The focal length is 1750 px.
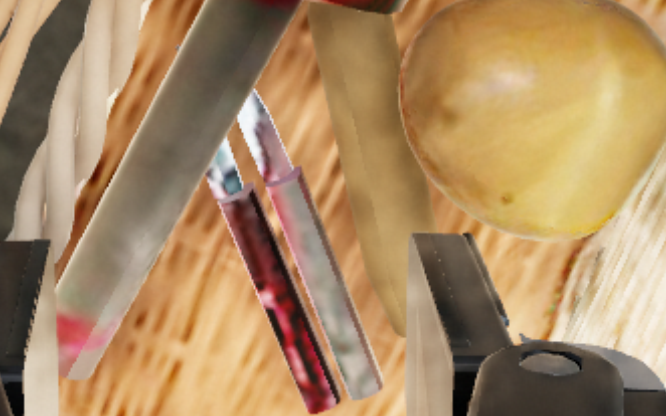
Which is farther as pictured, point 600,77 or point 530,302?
point 530,302

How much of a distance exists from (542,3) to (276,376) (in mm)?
129

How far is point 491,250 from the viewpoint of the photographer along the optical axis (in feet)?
1.529

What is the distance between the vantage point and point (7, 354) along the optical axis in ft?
0.508

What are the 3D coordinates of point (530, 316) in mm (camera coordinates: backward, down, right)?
(-472, 29, 52)

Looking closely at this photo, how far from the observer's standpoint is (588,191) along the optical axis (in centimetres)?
41.8

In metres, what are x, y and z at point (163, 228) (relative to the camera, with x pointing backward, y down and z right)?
(-0.440, 0.005, -0.043)

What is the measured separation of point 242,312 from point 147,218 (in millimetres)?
47

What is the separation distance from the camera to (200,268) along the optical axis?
465 mm

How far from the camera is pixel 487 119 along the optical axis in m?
0.406

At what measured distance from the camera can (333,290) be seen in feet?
1.499

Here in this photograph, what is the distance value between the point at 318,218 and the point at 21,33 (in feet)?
0.742

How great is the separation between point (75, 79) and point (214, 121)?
3.72 inches

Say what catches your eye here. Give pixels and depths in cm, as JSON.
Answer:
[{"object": "thread snips", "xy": [357, 370], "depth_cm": 46.4}]

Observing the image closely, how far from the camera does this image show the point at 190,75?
42.3 cm

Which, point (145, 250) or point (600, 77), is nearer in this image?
point (600, 77)

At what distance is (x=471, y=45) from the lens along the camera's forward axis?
1.333ft

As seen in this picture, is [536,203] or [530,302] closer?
[536,203]
